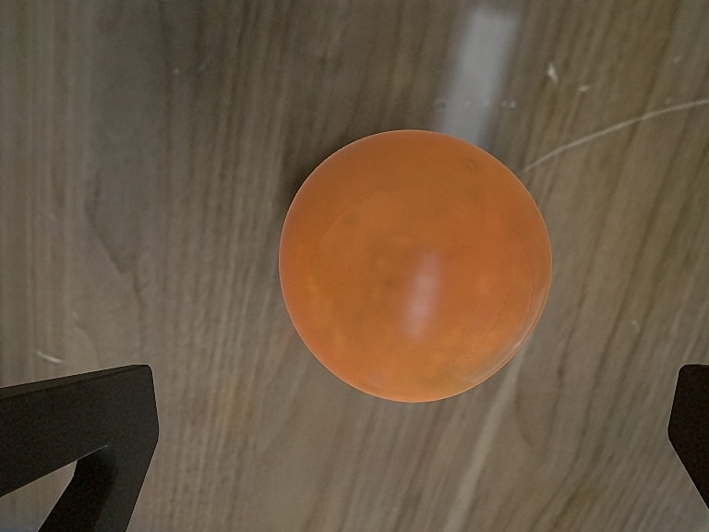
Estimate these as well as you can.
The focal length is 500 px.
What's the distance to the point at [146, 320] from the camera position? Roughly is fine.
roughly 19 centimetres

If I'm looking through this camera, how far away is the orange ball at [430, 262]? Roughly is fine.
roughly 11 centimetres

Let me know the depth of the point at [548, 87]. Roughly is fine.
roughly 17 centimetres

